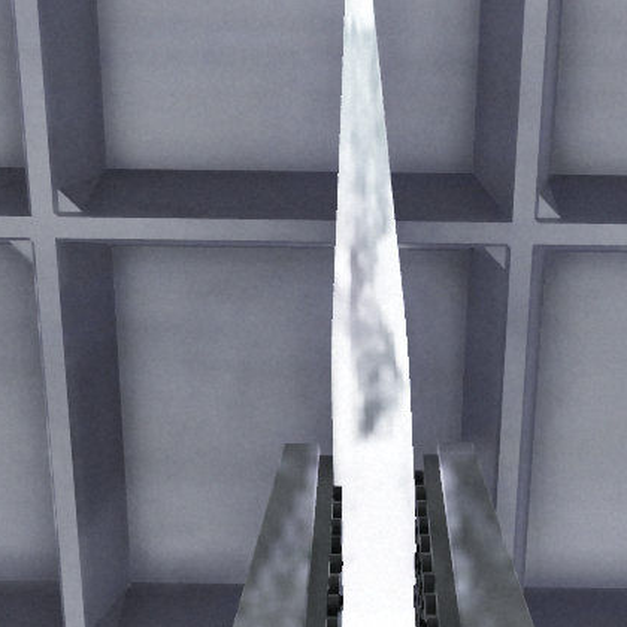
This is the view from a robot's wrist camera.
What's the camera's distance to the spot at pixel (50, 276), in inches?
Approximately 6.1 inches.
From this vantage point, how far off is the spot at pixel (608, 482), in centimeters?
Approximately 17.5 centimeters.
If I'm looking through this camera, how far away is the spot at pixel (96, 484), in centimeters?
Approximately 16.9 centimeters.
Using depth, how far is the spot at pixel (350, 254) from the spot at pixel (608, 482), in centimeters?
Approximately 6.9 centimeters.
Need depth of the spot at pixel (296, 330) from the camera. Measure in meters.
Approximately 0.170 meters.
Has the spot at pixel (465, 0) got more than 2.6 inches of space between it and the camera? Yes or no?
Yes.
